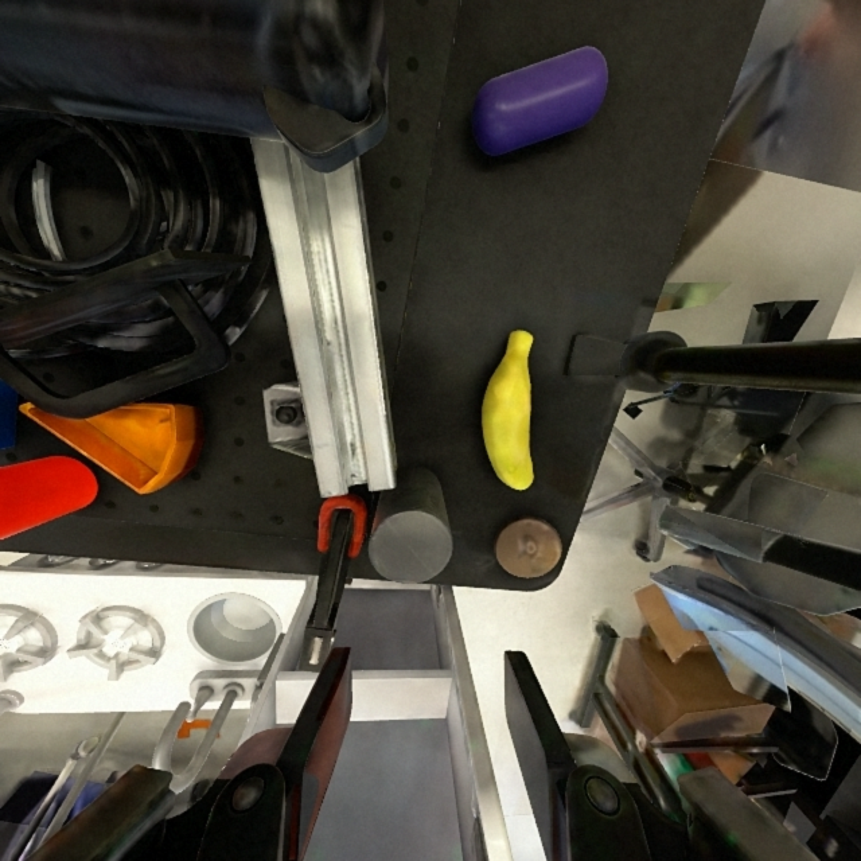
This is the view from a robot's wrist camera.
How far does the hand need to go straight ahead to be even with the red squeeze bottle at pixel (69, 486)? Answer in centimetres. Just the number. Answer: 5.8
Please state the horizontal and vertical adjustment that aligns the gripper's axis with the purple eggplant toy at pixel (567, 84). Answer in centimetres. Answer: right: 6.7 / up: 25.2
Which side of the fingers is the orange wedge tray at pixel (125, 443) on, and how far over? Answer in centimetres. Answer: left: 17.5
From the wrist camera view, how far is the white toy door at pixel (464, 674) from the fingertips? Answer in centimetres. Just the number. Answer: 9.1
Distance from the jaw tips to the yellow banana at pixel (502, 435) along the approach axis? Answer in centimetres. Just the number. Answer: 6.9
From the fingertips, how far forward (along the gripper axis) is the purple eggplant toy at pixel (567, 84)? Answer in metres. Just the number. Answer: 0.019
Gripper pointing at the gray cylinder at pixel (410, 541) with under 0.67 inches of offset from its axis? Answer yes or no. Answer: no
